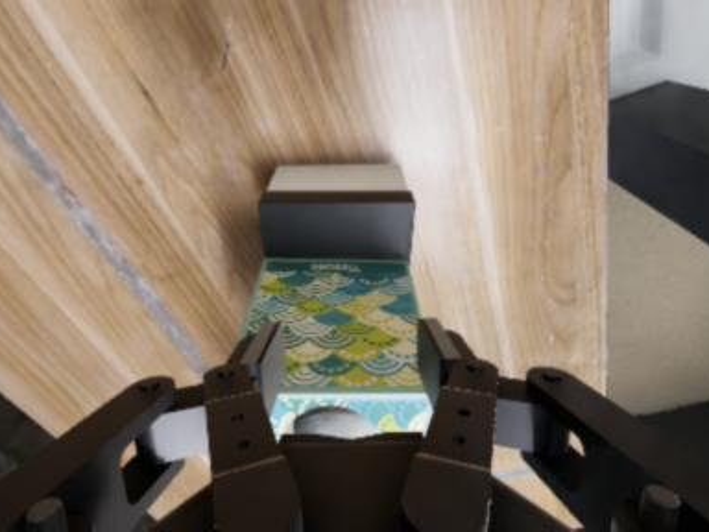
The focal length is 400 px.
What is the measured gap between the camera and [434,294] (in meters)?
0.436

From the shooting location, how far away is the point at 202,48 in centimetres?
30.5

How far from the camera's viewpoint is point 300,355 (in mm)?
226

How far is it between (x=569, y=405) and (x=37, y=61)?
0.409 meters

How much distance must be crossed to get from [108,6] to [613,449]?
1.253ft

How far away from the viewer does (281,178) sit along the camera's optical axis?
0.329 m

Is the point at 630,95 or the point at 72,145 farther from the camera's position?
the point at 630,95

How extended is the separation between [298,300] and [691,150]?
642 millimetres

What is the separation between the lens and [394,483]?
2.86 inches

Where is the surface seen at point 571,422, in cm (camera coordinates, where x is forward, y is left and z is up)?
(9.1, -4.8, -3.5)

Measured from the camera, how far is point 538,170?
36.3 cm

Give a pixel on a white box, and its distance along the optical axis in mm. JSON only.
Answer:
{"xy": [360, 176], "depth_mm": 332}

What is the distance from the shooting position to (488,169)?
1.185ft

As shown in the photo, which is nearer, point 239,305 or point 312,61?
point 312,61

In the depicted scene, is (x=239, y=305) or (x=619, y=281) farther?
(x=619, y=281)

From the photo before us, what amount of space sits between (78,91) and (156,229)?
128 millimetres

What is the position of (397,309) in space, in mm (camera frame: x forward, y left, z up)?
(263, -28, -28)

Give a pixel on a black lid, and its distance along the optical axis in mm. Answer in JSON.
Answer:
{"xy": [346, 229], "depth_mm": 298}

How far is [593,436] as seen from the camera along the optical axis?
85mm
